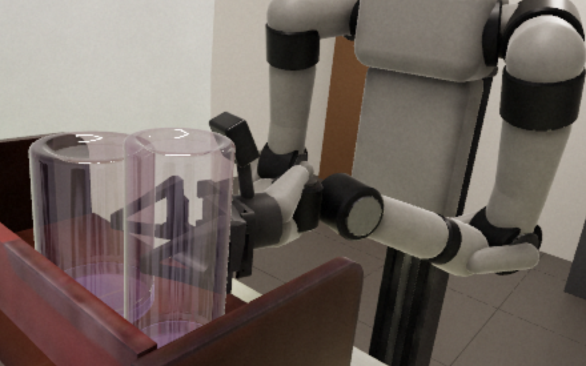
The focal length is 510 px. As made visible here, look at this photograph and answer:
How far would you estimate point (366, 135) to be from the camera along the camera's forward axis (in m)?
0.825

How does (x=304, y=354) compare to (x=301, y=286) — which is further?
(x=304, y=354)

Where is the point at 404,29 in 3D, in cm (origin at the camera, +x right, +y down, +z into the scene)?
(15.7, -21.7, 71.8)

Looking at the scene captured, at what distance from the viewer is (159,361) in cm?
23.8

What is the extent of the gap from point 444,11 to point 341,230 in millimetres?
343

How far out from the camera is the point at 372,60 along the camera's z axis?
766 mm

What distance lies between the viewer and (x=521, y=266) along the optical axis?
2.230 feet

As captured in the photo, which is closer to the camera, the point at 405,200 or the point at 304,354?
the point at 304,354

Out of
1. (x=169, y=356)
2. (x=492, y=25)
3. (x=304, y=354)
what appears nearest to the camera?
(x=169, y=356)

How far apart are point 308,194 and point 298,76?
326 mm

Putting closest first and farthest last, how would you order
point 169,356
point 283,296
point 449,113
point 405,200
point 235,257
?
point 169,356 < point 283,296 < point 235,257 < point 449,113 < point 405,200

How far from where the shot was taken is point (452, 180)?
775mm

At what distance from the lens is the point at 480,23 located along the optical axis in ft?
2.177

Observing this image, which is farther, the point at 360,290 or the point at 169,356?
the point at 360,290

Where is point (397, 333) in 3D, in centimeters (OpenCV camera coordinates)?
(20.8, 29.9, 102.2)

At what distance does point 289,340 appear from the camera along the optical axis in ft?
1.043

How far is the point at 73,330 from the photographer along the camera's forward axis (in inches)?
11.09

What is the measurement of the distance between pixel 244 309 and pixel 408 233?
1.168 feet

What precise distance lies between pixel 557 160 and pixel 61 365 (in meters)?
0.585

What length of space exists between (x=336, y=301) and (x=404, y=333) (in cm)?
72.1

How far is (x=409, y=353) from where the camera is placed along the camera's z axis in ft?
3.273

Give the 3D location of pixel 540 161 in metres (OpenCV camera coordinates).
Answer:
(0.302, -0.026, 0.626)

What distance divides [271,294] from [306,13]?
1.831 feet
